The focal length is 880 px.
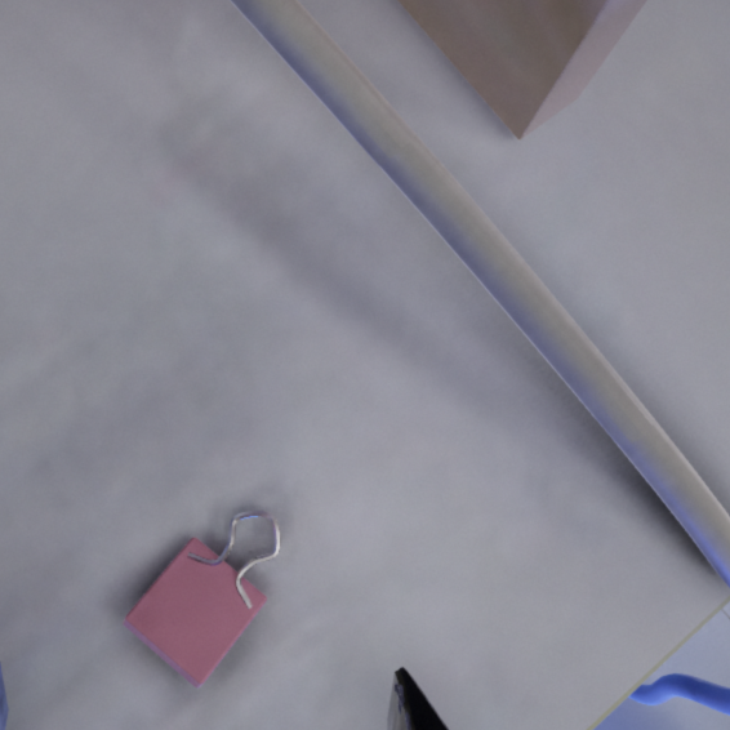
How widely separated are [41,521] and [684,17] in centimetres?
16.0

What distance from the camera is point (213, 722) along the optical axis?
152 mm

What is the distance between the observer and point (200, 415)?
0.526ft

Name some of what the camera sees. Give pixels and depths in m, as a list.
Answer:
- pink block [197,602]: 0.150 m

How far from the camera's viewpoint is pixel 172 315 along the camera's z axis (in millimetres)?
163

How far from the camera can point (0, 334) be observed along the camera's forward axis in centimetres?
16.0

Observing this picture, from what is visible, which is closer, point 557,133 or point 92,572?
point 92,572

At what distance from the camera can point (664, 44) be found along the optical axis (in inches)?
7.09

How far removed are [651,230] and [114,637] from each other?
4.91 inches

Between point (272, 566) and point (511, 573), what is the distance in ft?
0.139

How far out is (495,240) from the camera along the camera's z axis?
0.438ft

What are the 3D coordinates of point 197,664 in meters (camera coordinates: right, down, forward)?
(-0.028, 0.049, 0.147)

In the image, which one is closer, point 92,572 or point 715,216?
point 92,572

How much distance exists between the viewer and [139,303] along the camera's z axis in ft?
0.534

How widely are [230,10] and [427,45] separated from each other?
41 millimetres

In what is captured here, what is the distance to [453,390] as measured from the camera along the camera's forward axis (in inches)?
6.48

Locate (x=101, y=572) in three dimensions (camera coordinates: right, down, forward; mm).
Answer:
(-46, 36, 154)
